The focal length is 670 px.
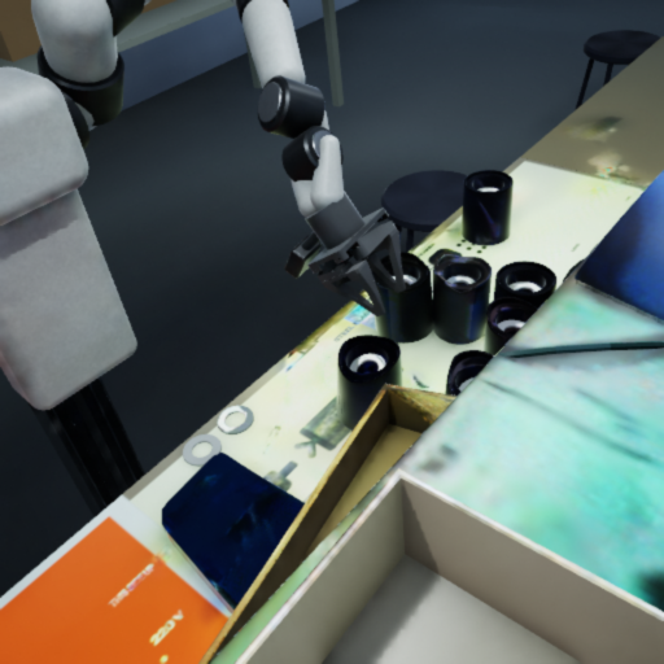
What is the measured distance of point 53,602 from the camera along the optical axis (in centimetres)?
84.0

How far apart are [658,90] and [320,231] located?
1429 millimetres

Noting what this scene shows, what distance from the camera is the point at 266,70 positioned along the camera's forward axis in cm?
79.0

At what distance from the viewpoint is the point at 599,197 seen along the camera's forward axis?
1.42m

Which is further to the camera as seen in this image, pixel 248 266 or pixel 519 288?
pixel 248 266

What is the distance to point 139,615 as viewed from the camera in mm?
815

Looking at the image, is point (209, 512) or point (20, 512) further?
point (20, 512)

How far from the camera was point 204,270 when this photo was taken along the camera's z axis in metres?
2.71

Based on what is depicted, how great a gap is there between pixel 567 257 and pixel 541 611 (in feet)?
3.45

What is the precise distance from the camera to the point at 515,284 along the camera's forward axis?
1.08 m

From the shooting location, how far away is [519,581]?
31.2cm

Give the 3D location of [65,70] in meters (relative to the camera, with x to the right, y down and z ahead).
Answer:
(-0.298, -0.292, 0.753)

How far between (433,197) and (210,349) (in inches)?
35.99

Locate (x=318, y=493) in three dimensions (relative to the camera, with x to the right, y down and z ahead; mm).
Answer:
(-14, 162, 677)

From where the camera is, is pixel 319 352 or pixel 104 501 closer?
pixel 319 352

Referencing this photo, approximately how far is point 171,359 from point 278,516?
153.1 cm

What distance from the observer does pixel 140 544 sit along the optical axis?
0.89 metres
